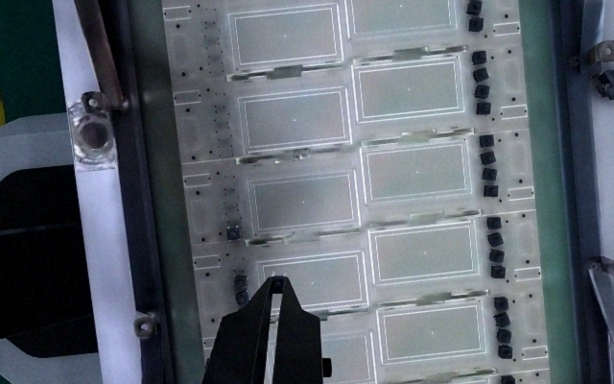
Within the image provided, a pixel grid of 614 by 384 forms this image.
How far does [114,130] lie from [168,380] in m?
0.133

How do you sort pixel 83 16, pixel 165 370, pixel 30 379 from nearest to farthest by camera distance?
pixel 83 16 → pixel 165 370 → pixel 30 379

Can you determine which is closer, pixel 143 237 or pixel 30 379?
pixel 143 237

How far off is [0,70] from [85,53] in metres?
0.950

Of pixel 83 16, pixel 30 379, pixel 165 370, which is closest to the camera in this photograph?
pixel 83 16

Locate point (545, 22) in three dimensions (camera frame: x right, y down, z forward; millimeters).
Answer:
(128, -91, 217)

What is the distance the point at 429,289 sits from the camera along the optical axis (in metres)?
0.220

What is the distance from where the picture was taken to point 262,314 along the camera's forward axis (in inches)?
4.83

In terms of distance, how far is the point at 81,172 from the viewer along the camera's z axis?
21.1 centimetres

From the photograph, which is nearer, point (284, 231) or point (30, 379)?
point (284, 231)

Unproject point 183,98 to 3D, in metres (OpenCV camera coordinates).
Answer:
(-0.065, -0.049, 0.214)

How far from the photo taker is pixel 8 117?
931mm

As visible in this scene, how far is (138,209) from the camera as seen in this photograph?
0.207m

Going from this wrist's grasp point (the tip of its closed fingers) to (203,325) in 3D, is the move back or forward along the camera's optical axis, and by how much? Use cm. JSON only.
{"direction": "forward", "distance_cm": 6.0}

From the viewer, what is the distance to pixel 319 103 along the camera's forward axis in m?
0.215

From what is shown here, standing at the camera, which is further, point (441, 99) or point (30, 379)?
point (30, 379)

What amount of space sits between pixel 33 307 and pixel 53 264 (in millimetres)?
57

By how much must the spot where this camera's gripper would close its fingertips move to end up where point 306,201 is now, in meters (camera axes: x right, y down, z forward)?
(0.011, -0.029, 0.058)

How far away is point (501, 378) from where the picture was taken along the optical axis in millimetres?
221

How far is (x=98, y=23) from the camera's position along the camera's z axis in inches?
7.38

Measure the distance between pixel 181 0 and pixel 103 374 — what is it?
7.93 inches

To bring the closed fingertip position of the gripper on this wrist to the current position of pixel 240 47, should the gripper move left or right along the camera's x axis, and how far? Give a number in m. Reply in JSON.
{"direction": "left", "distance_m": 0.024}

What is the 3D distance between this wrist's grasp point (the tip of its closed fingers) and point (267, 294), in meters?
0.022

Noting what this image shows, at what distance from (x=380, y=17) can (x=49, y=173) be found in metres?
0.639

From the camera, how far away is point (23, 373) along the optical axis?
0.675m

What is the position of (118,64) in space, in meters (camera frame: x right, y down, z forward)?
(-0.095, -0.064, 0.204)

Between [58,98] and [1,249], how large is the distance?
55.3cm
